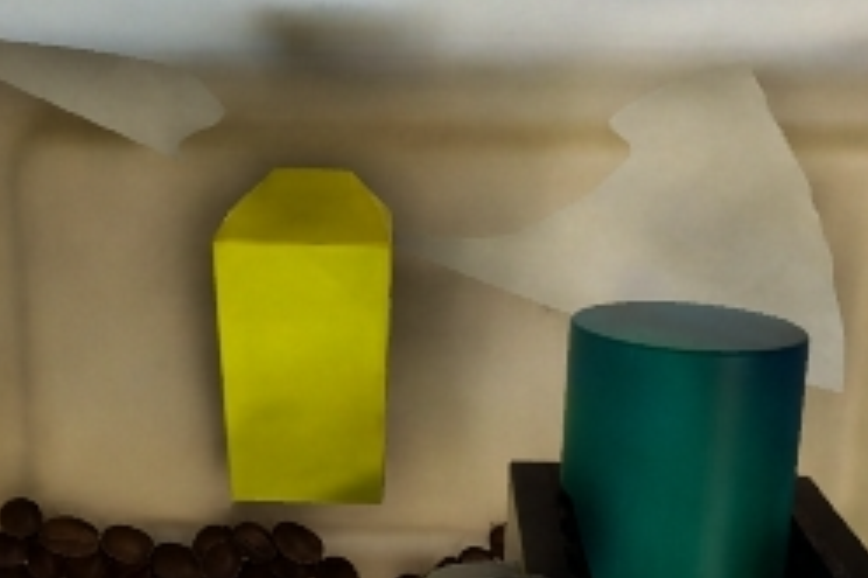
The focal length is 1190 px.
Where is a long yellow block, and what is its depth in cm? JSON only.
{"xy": [292, 369], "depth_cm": 20.8}
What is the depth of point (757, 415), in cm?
13.8
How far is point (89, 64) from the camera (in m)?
0.216
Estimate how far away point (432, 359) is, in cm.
22.7
